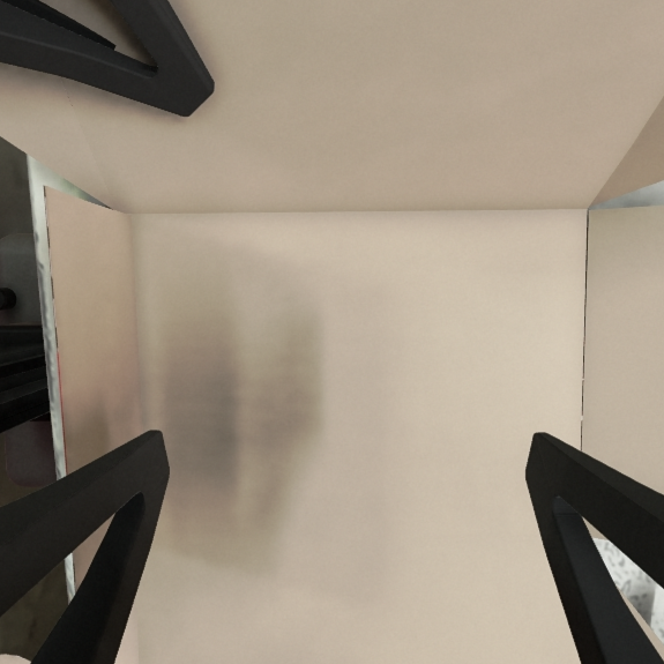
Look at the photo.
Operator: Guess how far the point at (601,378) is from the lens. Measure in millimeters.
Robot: 184 millimeters
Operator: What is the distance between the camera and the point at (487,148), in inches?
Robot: 6.1 inches
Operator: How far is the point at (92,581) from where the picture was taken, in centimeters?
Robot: 9.6 centimeters
